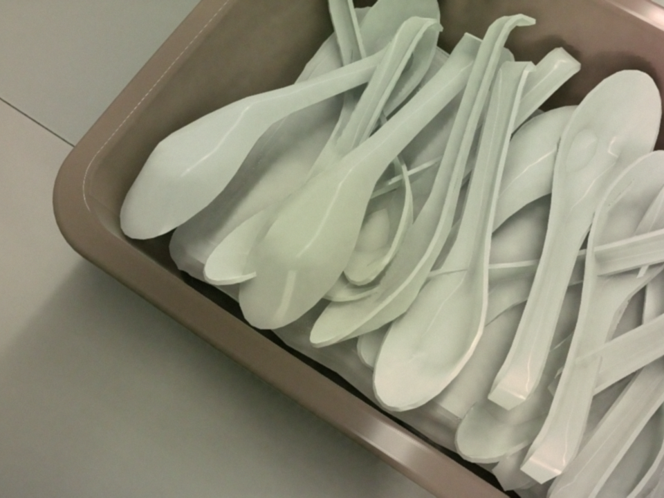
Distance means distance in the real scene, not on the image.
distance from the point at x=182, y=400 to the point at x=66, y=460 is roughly 57mm
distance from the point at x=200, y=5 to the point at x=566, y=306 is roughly 201mm
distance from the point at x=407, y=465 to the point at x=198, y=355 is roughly 142mm
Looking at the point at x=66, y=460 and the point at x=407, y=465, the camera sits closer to the point at x=407, y=465.
